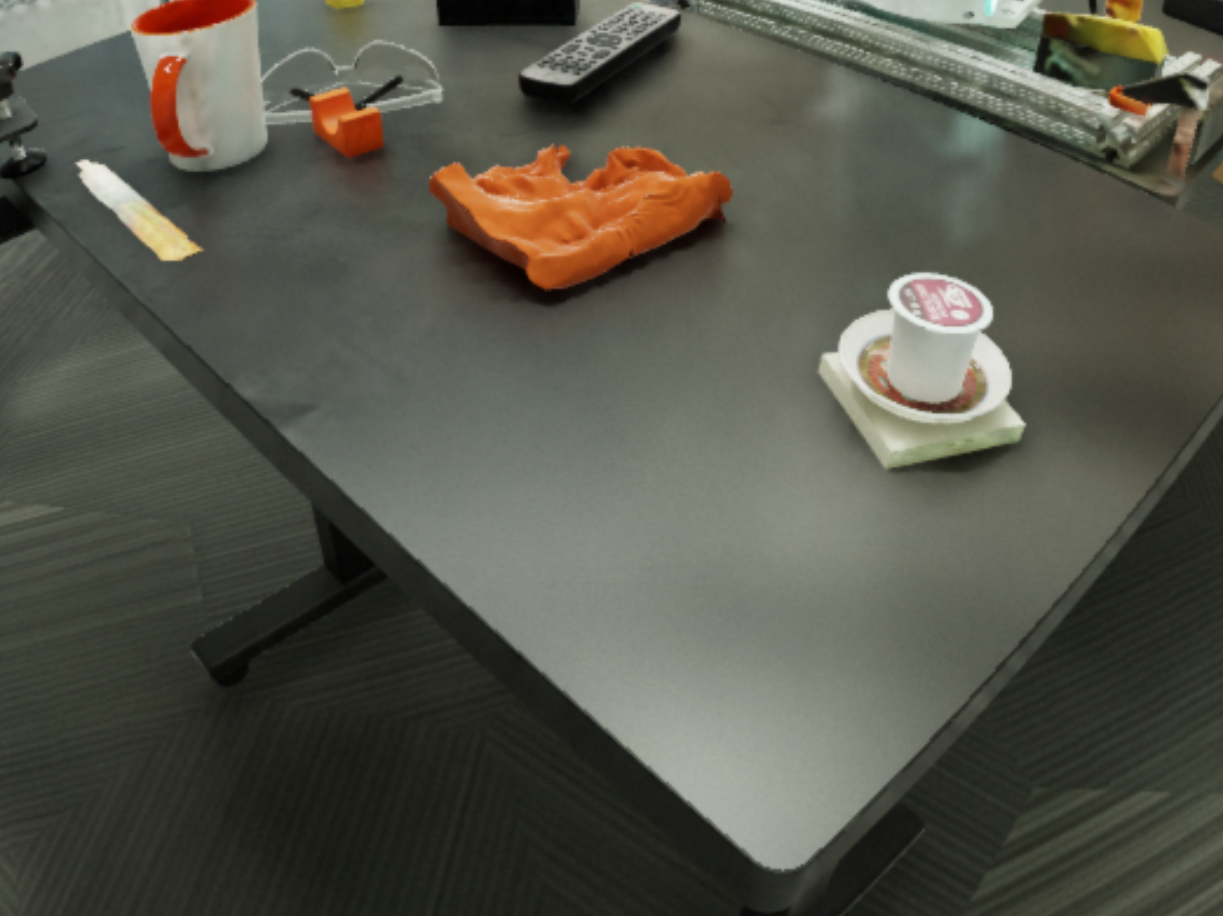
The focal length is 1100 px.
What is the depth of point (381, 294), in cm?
61.4
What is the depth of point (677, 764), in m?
0.377
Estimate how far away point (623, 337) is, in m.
0.569
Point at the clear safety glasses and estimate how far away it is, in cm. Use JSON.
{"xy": [386, 64], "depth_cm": 83.6}
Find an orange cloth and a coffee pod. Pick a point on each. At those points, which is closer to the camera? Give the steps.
Orange cloth: pixel (510, 200), depth ≈ 62.9 cm
Coffee pod: pixel (937, 353), depth ≈ 46.6 cm
Comparison: 46.6 < 62.9
Closer: coffee pod
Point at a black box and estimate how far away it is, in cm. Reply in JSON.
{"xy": [458, 1], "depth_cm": 93.5}
